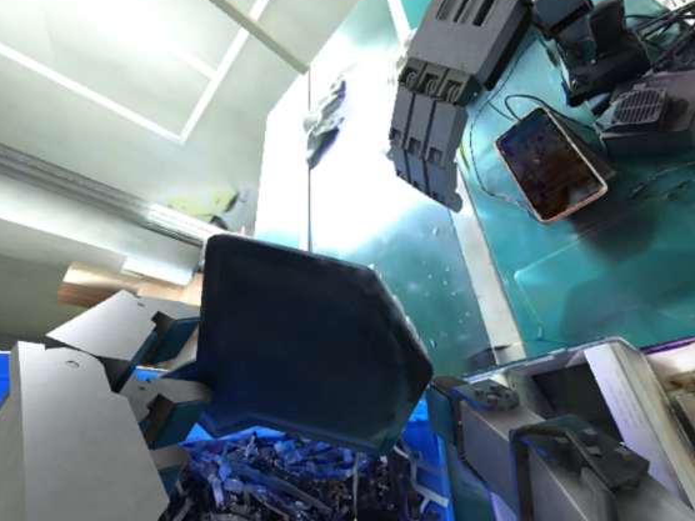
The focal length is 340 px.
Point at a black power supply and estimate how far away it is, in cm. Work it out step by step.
Position in the image: (645, 123)
Endpoints: (653, 75), (677, 151)
Size in the image = √((677 - 653)² + (151 - 75)²) = 80 px
Actual size ≈ 8.8 cm
Distance from the camera = focal length × actual size / size in the image = 340 × 8.8 / 80 = 37.4 cm
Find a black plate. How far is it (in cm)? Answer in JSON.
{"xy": [270, 310], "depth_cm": 15.6}
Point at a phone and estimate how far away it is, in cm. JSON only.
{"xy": [530, 140], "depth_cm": 45.5}
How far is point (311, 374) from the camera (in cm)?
17.1
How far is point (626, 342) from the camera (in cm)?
24.4
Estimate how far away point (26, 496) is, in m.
0.05
